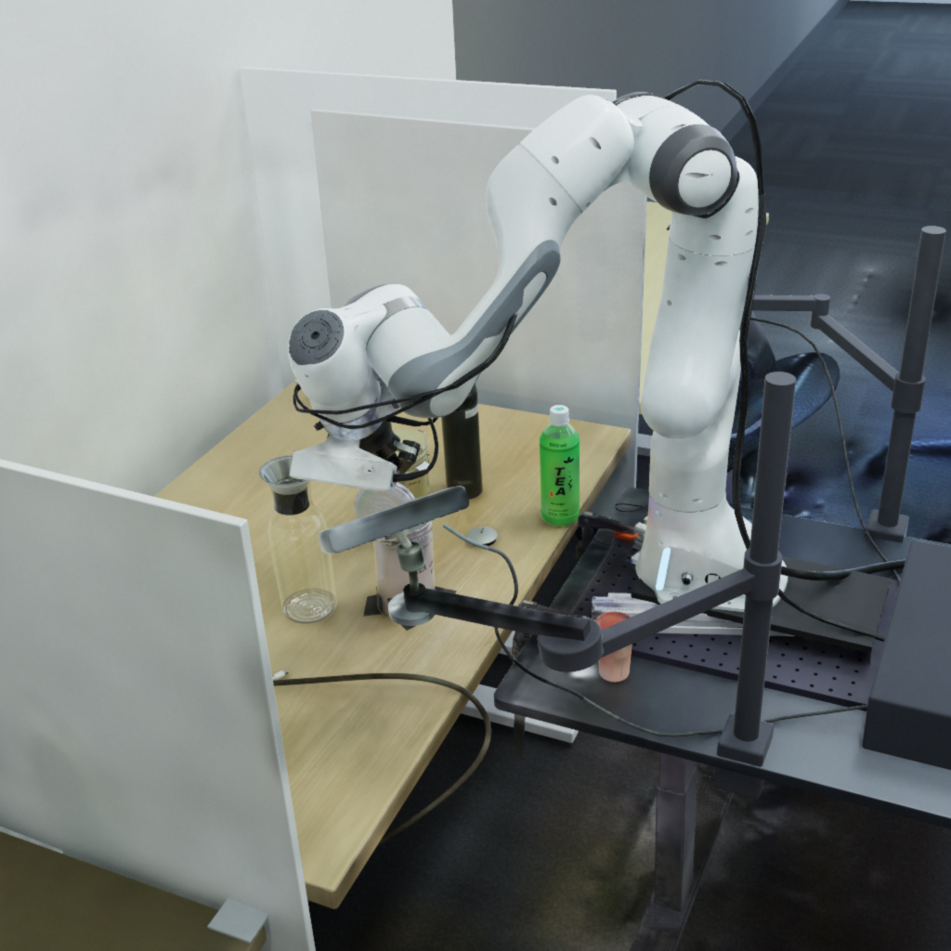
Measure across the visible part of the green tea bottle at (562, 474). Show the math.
True span ≈ 6.4 cm
Opposite edges: (540, 474), (579, 474)
Apparent span = 579 - 540 = 39 px
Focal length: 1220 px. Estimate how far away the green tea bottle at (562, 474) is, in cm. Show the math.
Depth = focal length * true span / apparent span = 1220 * 6.4 / 39 = 200.2 cm
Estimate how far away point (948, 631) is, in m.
1.64
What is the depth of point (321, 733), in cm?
164.7
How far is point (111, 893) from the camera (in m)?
1.43
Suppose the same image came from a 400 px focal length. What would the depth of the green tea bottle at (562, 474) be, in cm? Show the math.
Depth = focal length * true span / apparent span = 400 * 6.4 / 39 = 65.6 cm
